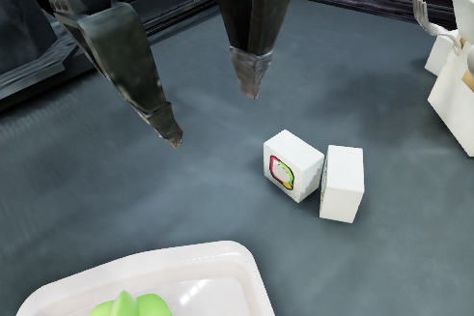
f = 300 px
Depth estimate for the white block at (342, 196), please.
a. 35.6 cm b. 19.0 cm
b.
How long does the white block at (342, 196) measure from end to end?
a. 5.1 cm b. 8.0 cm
a.
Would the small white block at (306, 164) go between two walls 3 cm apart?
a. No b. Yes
a.
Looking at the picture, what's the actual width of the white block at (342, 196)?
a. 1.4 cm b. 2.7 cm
b.
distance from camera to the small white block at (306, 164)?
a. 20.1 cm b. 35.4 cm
a.
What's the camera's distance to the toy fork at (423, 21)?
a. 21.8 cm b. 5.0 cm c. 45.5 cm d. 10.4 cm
a.
